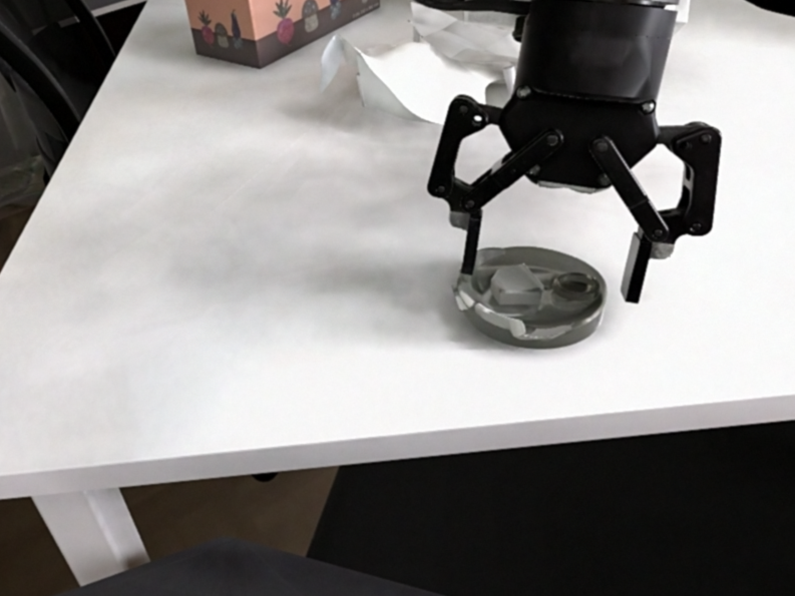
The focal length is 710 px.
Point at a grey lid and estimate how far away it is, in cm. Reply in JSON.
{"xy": [562, 298], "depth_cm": 42.9}
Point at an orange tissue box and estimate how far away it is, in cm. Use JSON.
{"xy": [242, 17], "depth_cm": 80.6}
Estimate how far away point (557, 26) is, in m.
0.358
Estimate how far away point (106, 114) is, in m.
0.777
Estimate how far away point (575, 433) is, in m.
0.379
